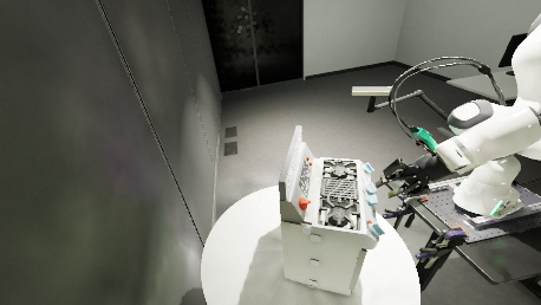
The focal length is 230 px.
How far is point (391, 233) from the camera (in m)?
1.031
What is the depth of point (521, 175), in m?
1.121
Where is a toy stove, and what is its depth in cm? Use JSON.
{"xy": [331, 234], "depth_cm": 68.3}
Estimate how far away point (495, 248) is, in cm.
86.6
